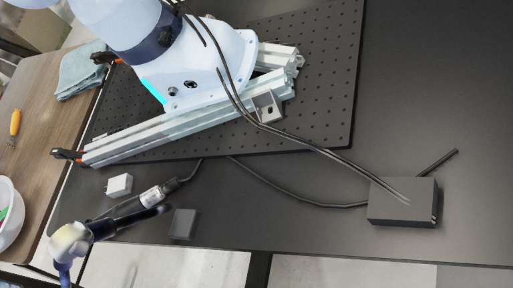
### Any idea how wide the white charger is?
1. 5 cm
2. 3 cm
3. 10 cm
1

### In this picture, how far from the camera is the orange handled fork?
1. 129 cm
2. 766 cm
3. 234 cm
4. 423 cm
1

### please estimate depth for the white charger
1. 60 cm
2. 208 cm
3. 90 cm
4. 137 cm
3

